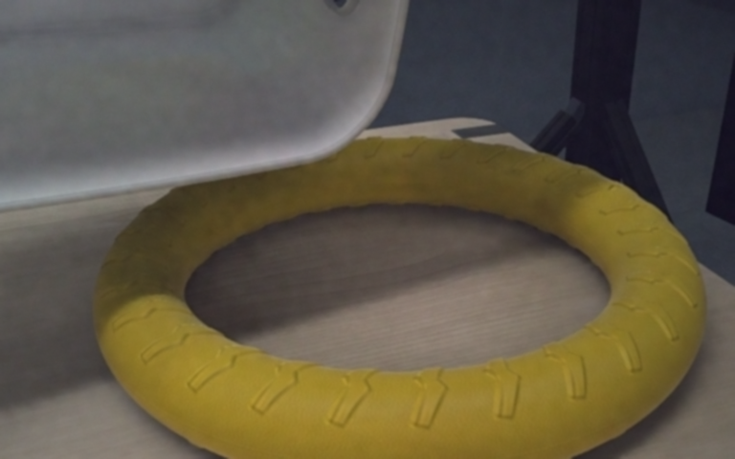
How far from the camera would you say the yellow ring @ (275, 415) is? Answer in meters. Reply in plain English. Roughly 0.288 m from the viewpoint.
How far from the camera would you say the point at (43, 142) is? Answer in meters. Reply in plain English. Roughly 0.334 m from the viewpoint.
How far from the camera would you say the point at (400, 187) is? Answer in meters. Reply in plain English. Roughly 0.502 m from the viewpoint.
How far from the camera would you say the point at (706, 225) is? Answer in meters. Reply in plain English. Roughly 1.844 m from the viewpoint.
